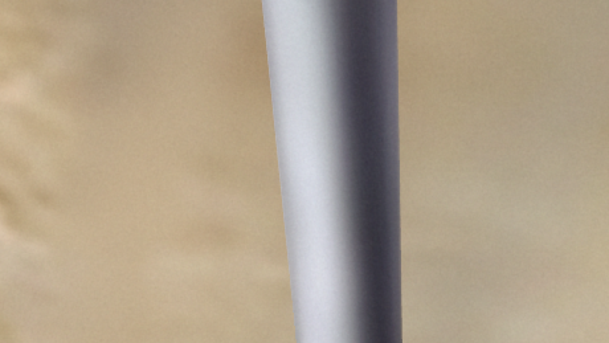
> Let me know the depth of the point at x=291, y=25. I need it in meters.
around 0.061 meters
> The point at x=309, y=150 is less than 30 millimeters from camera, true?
nope
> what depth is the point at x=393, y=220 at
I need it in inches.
around 2.9 inches
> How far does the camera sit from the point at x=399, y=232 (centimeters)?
around 7.6 centimeters
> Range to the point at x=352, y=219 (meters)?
around 0.070 meters
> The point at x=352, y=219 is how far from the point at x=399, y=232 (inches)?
around 0.3 inches
